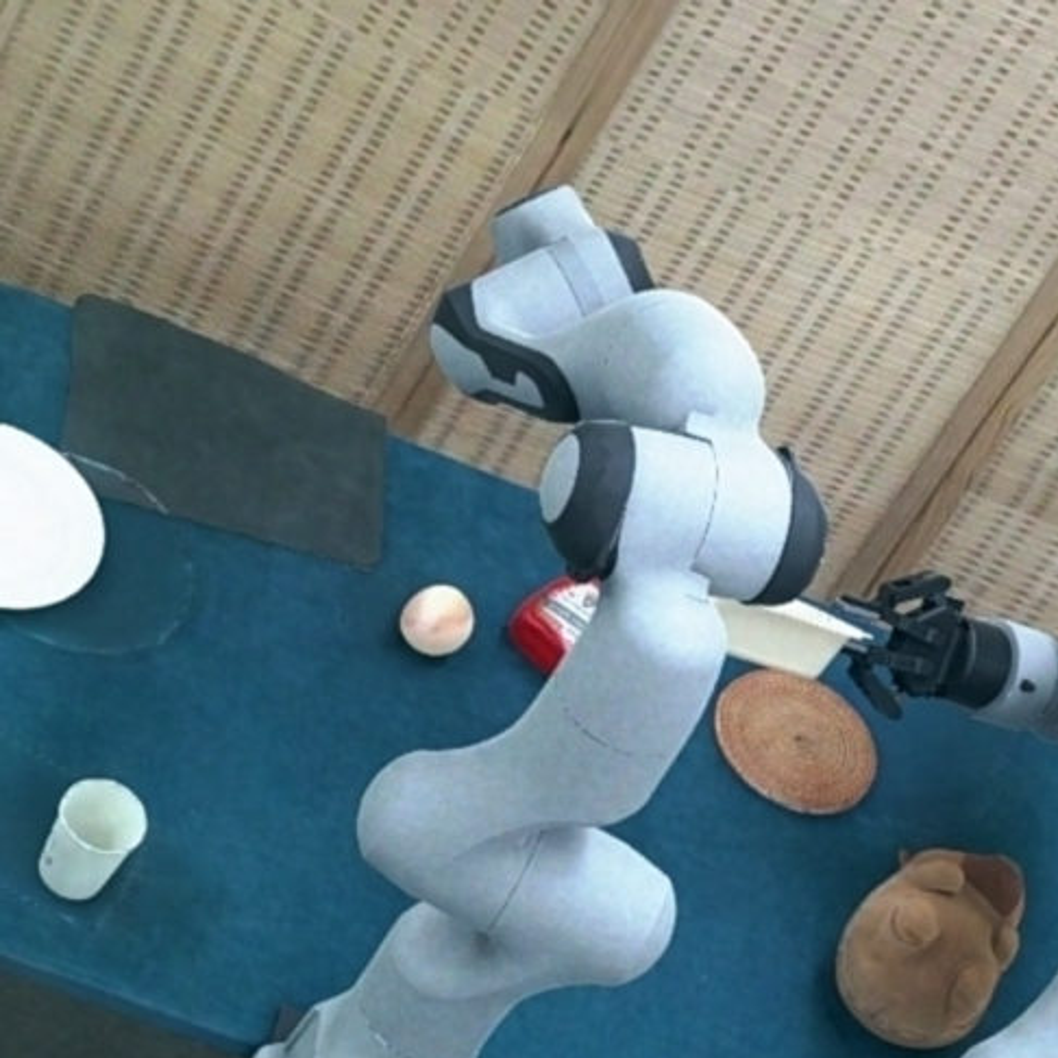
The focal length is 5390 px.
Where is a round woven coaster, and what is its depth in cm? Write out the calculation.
Position in the image: (778, 756)
Endpoints: (723, 693), (868, 790)
Size in pixels = √((868 - 723)² + (790 - 693)²) = 174 px
Physical size ≈ 15.6 cm
Depth = focal length · physical size / size in pixels = 5390 · 15.6 / 174 = 483.2 cm
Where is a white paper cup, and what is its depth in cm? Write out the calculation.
Position in the image: (85, 828)
Endpoints: (46, 883), (128, 788)
Size in pixels = √((128 - 46)² + (883 - 788)²) = 125 px
Physical size ≈ 10.2 cm
Depth = focal length · physical size / size in pixels = 5390 · 10.2 / 125 = 439.8 cm
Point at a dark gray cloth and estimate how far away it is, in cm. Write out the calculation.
Position in the image: (179, 397)
Endpoints: (68, 387), (385, 475)
Size in pixels = √((385 - 68)² + (475 - 387)²) = 329 px
Physical size ≈ 29.3 cm
Depth = focal length · physical size / size in pixels = 5390 · 29.3 / 329 = 480.0 cm
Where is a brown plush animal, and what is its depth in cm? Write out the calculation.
Position in the image: (926, 969)
Endpoints: (862, 901), (998, 978)
Size in pixels = √((998 - 862)² + (978 - 901)²) = 156 px
Physical size ≈ 13.5 cm
Depth = focal length · physical size / size in pixels = 5390 · 13.5 / 156 = 466.4 cm
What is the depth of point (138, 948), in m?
4.349
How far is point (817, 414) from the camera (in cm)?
515.0
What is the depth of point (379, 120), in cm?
494.6
